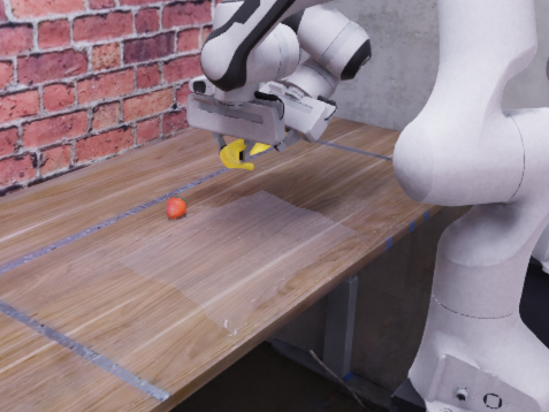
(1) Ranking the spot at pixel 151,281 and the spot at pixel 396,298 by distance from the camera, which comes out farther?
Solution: the spot at pixel 396,298
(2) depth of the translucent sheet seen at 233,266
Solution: 135 cm
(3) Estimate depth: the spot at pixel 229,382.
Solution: 246 cm
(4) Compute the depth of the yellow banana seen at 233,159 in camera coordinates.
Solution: 138 cm
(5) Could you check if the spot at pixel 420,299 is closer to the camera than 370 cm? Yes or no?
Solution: yes
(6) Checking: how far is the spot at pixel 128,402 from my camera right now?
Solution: 100 cm
